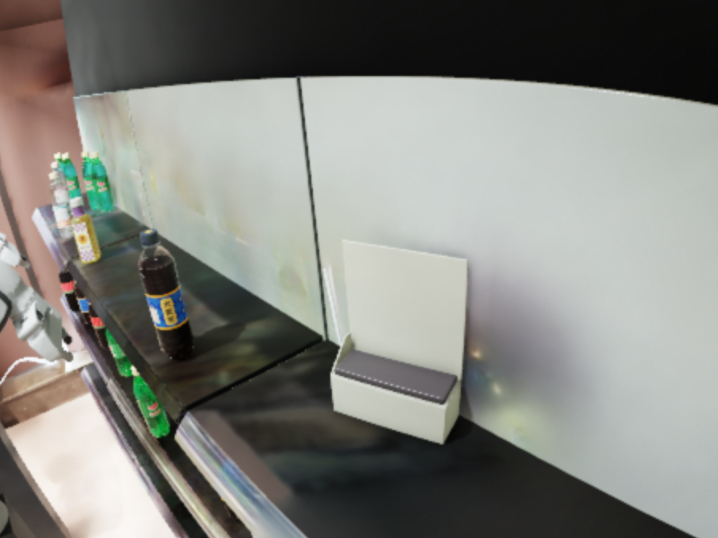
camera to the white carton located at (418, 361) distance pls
Around 0.66 m.
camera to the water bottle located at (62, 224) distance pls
Around 1.42 m.
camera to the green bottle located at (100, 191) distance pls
Around 1.63 m.
